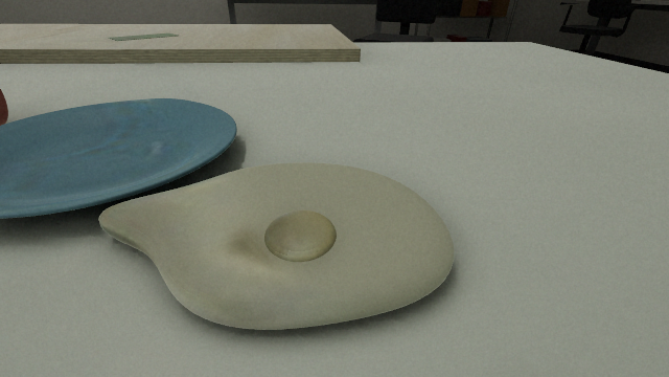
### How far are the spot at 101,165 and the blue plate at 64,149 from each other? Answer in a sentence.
I get 1.1 inches.

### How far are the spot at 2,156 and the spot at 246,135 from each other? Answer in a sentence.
I get 3.5 inches.

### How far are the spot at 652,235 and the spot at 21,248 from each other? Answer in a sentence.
I get 7.0 inches.

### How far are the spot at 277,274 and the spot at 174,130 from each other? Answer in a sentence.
I get 4.4 inches.

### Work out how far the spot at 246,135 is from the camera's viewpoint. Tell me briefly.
About 6.0 inches.

